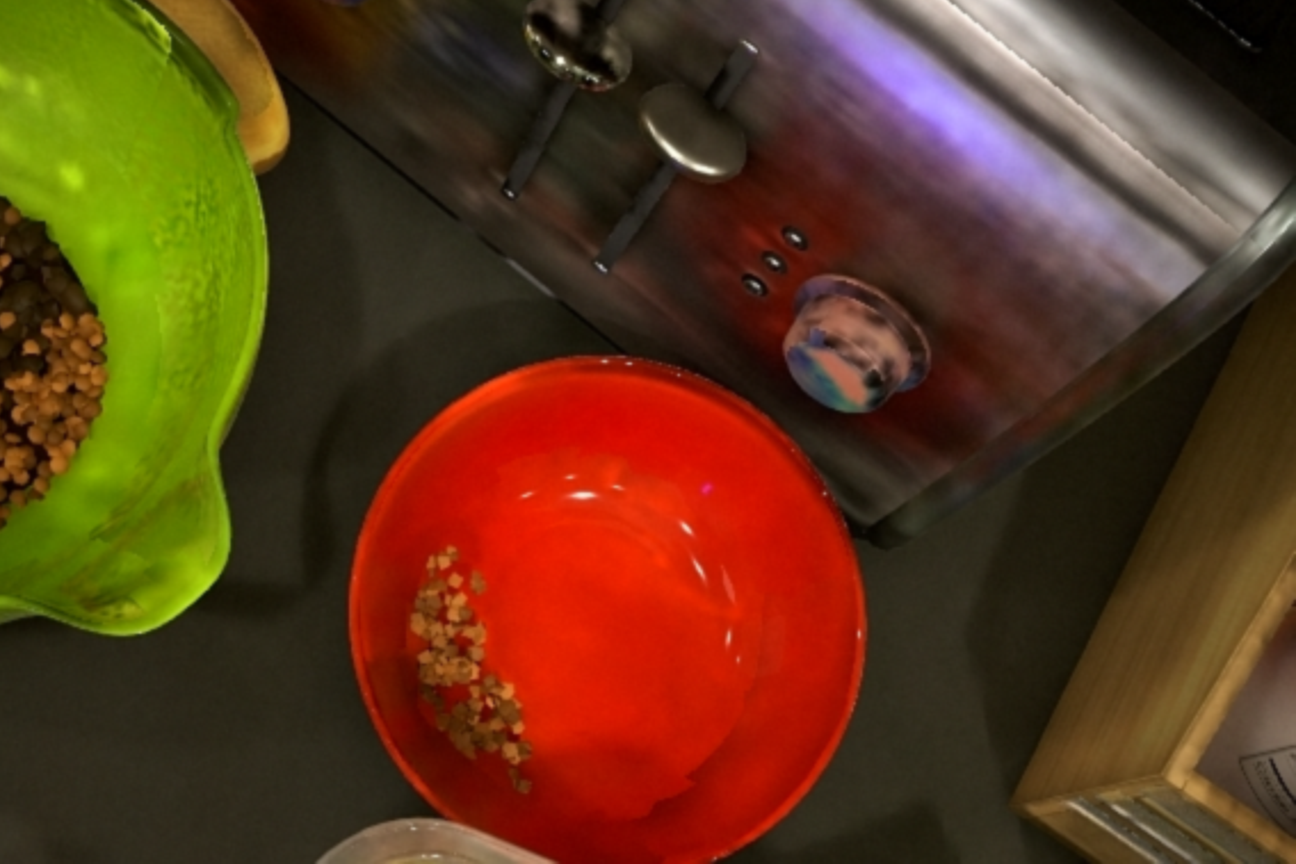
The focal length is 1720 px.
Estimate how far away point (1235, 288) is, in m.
0.375
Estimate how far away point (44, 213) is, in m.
0.498
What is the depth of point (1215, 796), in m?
0.447
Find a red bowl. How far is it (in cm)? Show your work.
Pixel: (589, 582)
Endpoints: (349, 609), (864, 609)
Size in the image = 864 − 349 = 515 px
Physical size ≈ 14.0 cm
Depth = focal length × physical size ÷ size in the image = 1720 × 14.0 ÷ 515 = 46.8 cm
